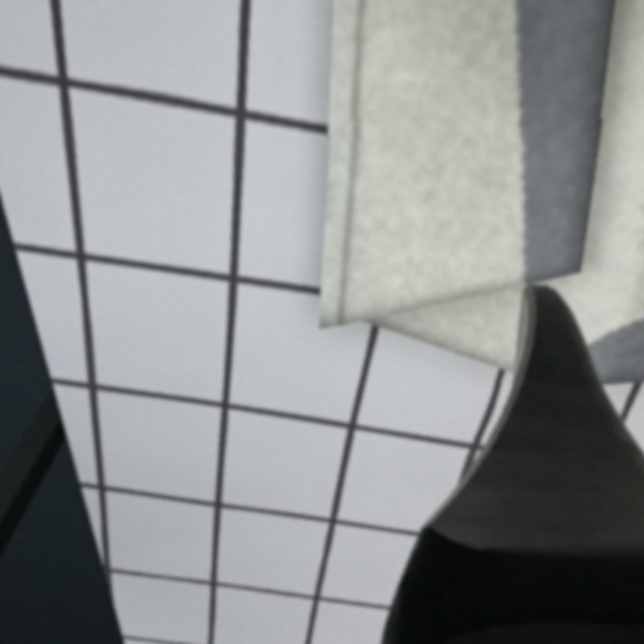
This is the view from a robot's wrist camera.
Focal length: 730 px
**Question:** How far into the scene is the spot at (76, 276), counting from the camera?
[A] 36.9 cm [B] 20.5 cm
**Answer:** B

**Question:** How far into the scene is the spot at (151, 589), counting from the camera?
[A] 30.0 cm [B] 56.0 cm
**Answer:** A

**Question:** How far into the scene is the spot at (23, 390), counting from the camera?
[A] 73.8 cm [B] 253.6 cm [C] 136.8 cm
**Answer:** C

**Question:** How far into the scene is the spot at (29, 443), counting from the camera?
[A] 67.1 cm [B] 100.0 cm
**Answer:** A

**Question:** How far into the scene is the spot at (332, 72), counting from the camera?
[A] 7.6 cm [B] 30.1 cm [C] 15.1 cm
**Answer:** C

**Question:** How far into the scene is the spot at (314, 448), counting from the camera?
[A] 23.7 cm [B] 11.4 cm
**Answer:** A

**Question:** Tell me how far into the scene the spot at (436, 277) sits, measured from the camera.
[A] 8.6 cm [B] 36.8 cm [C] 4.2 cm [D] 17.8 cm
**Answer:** D

